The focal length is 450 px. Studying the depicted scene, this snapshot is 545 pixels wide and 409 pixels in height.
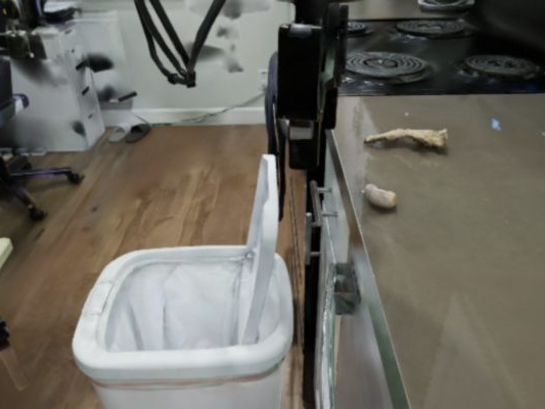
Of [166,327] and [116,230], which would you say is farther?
[116,230]

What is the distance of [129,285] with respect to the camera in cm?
97.5

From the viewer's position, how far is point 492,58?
95.8cm

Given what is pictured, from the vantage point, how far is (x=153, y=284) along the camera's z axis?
0.994 m

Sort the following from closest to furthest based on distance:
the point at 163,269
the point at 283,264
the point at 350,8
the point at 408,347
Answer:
the point at 408,347 → the point at 283,264 → the point at 163,269 → the point at 350,8

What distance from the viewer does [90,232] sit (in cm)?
204.7

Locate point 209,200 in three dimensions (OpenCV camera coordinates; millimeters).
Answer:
(-320, -18, 2260)

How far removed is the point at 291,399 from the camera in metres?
1.304

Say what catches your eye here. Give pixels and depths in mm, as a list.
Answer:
- brown ginger root (437, 143): 586 mm
- white bin (260, 279): 670 mm

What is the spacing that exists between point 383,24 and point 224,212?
1.145 metres

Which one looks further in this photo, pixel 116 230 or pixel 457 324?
pixel 116 230

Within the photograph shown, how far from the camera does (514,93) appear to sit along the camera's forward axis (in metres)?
0.795

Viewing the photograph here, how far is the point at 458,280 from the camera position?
14.97 inches

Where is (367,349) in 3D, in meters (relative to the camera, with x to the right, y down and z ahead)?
(0.098, 0.150, 0.460)

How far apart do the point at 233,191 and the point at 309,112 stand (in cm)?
206.0

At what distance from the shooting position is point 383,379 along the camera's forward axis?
391 mm

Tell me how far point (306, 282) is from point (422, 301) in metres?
0.679

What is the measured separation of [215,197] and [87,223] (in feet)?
2.014
